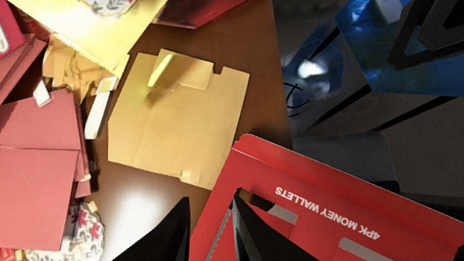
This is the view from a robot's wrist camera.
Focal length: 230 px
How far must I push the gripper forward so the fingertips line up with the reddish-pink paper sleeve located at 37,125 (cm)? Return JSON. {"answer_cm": 12.9}
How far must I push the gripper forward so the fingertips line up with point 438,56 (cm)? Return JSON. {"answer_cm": 12.2}
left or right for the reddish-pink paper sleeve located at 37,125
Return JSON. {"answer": "left"}
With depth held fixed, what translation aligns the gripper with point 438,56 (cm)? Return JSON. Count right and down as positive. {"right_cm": 19.8, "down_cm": -6.0}
